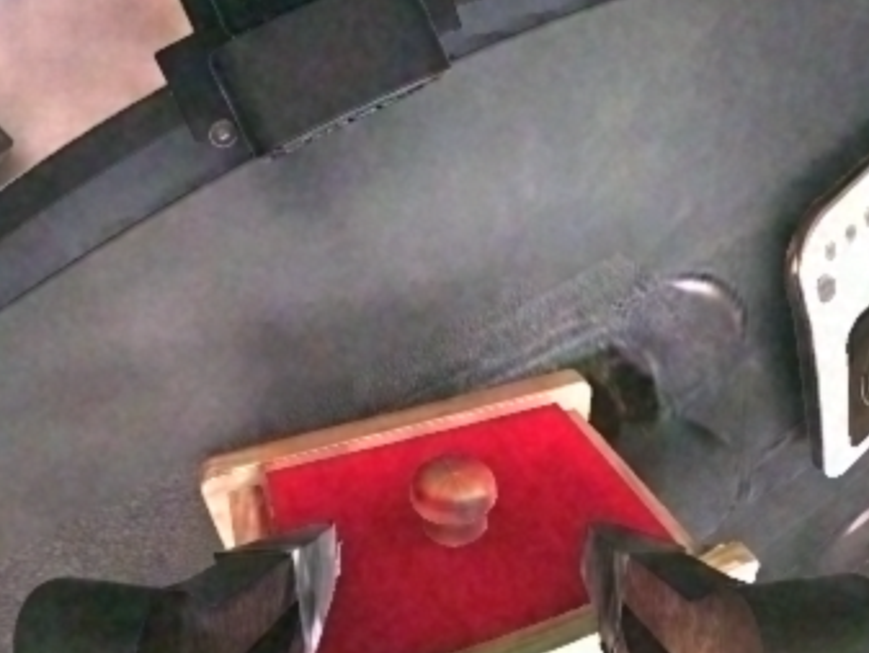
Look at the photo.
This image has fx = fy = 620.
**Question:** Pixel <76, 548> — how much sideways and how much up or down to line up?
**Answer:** left by 15.1 centimeters, down by 4.0 centimeters

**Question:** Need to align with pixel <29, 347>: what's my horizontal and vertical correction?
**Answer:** left by 13.4 centimeters, up by 4.2 centimeters

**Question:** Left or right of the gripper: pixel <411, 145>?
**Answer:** left

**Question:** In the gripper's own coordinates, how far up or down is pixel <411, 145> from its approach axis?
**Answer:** up by 9.7 centimeters

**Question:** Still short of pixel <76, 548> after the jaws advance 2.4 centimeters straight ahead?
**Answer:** yep

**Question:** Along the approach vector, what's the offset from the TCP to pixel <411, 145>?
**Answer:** 5.6 centimeters

